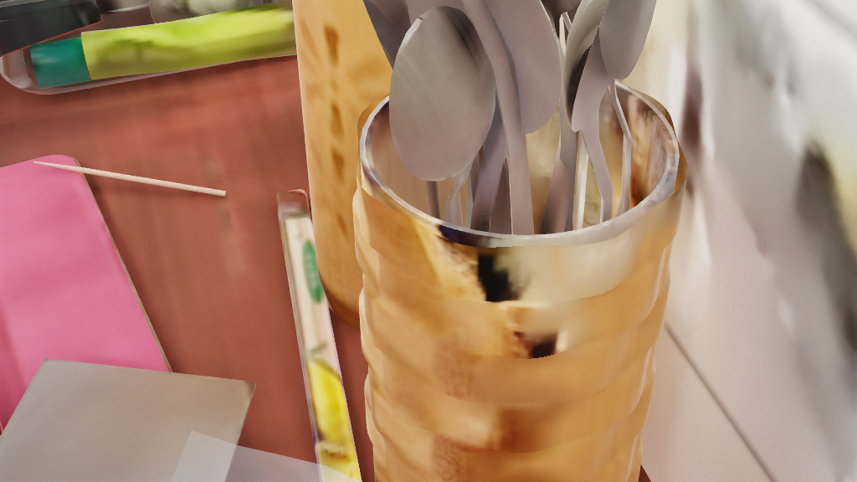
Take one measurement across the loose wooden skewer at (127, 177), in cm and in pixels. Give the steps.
True size ~ 8.9 cm
Edges: (33, 162), (225, 193)
Size in the image = sqrt((225 - 33)**2 + (193 - 162)**2) = 194 px
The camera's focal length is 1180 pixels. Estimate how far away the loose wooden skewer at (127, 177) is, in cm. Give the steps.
Distance from the camera = focal length * true size / size in the image = 1180 * 8.9 / 194 = 54.1 cm
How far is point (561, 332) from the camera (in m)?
0.312
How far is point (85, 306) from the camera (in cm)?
46.5
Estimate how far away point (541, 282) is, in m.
0.302
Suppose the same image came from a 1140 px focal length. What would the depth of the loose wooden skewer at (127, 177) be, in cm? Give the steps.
Distance from the camera = focal length * true size / size in the image = 1140 * 8.9 / 194 = 52.3 cm
